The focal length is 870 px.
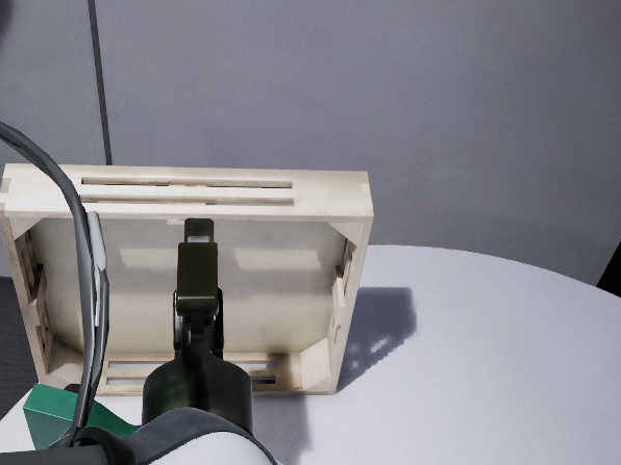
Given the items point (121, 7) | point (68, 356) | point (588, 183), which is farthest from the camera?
point (588, 183)

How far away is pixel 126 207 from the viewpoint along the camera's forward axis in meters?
0.698

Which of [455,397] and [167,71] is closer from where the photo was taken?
[455,397]

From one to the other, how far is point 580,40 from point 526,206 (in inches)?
14.93

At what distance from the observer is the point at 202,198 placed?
28.21 inches

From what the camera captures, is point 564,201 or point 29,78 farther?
point 564,201

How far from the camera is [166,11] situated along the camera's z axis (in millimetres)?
1360

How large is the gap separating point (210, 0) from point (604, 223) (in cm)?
85.6

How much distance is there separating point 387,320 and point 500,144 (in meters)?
0.640

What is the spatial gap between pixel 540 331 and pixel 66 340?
0.527 metres

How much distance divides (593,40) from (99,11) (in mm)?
771

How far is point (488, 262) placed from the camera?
1.071 m

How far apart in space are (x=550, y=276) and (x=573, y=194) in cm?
59.4

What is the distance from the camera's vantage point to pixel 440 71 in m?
1.419

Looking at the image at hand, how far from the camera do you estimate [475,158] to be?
155.9 cm

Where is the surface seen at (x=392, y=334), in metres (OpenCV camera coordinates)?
(0.092, 0.115, 0.985)

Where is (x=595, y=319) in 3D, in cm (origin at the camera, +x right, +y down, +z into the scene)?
(33.5, 10.3, 102.7)

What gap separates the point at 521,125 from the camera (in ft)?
4.908

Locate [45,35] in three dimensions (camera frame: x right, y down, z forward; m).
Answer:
(-0.425, -0.316, 1.405)

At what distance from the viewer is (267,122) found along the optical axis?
151.9 centimetres

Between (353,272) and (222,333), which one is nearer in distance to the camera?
(222,333)

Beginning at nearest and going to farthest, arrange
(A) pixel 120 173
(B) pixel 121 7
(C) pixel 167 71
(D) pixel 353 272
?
(A) pixel 120 173
(D) pixel 353 272
(B) pixel 121 7
(C) pixel 167 71

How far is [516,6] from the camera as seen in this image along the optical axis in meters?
1.322
